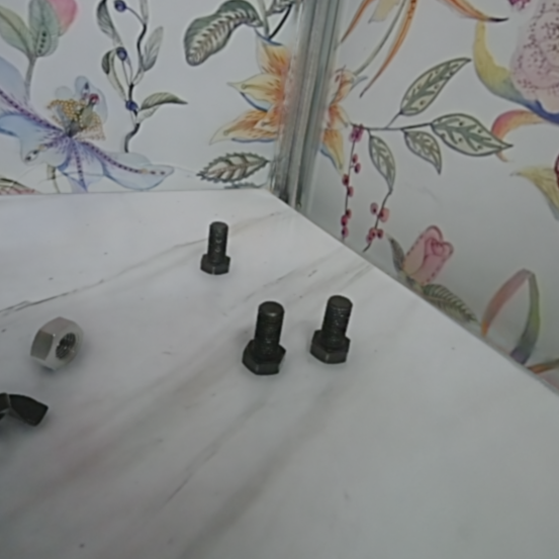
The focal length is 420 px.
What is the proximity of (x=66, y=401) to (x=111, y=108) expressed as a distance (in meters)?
0.385

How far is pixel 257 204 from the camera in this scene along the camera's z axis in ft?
1.678

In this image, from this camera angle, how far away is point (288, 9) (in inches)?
20.15

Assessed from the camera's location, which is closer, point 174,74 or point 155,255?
point 155,255

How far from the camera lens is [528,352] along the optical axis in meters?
0.368

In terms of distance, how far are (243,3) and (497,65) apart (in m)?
0.309

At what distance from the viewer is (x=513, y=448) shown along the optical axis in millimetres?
229

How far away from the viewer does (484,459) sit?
22.0 cm

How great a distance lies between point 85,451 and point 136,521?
42mm

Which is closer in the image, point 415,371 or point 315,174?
point 415,371

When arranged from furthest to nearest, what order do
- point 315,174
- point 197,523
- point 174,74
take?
point 315,174 > point 174,74 > point 197,523

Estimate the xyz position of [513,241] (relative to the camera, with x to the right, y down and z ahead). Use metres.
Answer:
(0.206, -0.035, 0.365)

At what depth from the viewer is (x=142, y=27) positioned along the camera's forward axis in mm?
461

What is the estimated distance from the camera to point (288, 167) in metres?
0.607

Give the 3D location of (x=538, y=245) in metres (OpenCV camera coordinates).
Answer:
(0.217, -0.030, 0.347)

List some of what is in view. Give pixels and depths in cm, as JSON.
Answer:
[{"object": "black screw", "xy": [268, 353], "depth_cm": 24.8}, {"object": "silver nut", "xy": [48, 344], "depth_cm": 22.3}]

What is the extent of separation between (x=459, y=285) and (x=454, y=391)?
0.185m

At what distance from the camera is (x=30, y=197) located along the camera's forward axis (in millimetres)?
435
